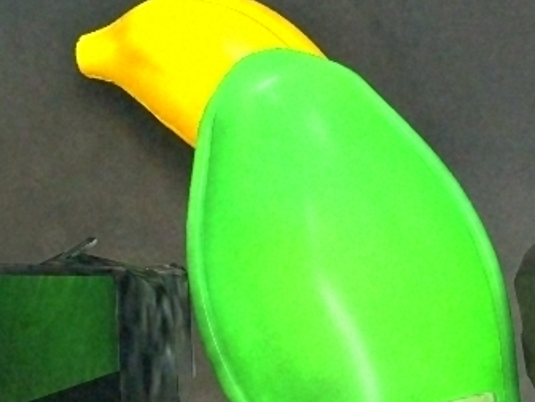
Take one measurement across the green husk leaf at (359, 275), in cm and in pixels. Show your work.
Physical size ≈ 3.4 cm
Edge pixels: (199, 333), (485, 231)
Size in pixels = √((485 − 199)² + (333 − 231)²) = 304 px
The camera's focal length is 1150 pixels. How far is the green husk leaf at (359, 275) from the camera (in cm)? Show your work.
Depth = focal length × physical size / size in pixels = 1150 × 3.4 / 304 = 12.9 cm
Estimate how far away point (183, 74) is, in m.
0.226
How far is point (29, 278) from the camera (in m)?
0.084
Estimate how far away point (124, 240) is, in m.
0.253
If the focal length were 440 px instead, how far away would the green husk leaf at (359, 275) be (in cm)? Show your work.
Depth = focal length × physical size / size in pixels = 440 × 3.4 / 304 = 4.9 cm
